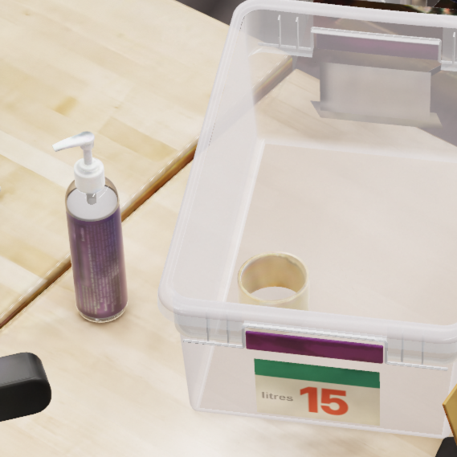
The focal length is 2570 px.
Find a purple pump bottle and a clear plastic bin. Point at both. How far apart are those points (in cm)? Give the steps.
Purple pump bottle: at (87, 230), depth ≈ 225.2 cm
Clear plastic bin: at (395, 246), depth ≈ 241.2 cm
Difference in the image plane ≈ 27.0 cm
Depth difference = 241.2 - 225.2 = 16.0 cm
Distance = sqrt(difference in the image plane^2 + depth difference^2) = sqrt(27.0^2 + 16.0^2) = 31.4 cm
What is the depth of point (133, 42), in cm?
261.6
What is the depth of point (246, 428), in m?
2.249
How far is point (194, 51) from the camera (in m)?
2.608
